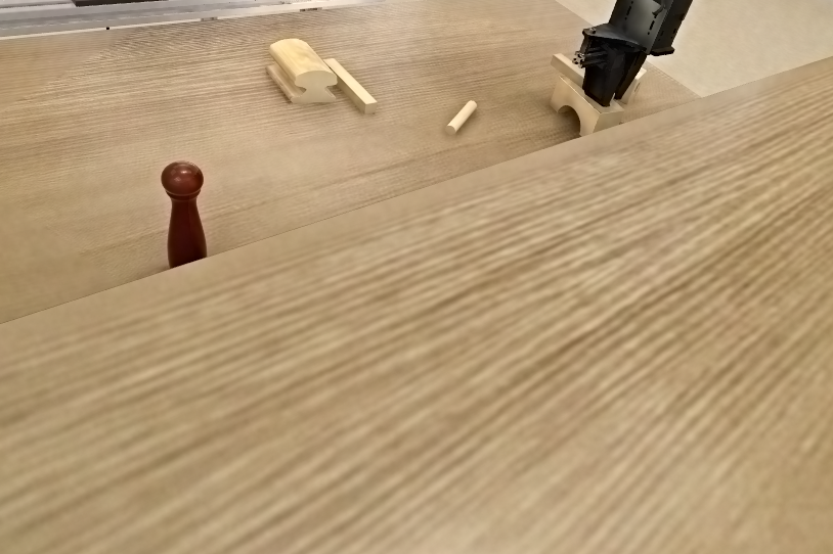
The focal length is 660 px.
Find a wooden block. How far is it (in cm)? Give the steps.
Pixel: (299, 83)
Endpoints: (273, 43), (326, 102)
Apparent size = √((326 - 273)² + (102 - 43)²) = 79 px
Actual size ≈ 6.0 cm
Distance from the camera = focal length · actual size / apparent size = 660 · 6.0 / 79 = 50.1 cm
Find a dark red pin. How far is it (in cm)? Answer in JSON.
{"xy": [184, 196], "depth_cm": 31.8}
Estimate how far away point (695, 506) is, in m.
0.175
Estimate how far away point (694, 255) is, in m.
0.259
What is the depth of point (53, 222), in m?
0.362
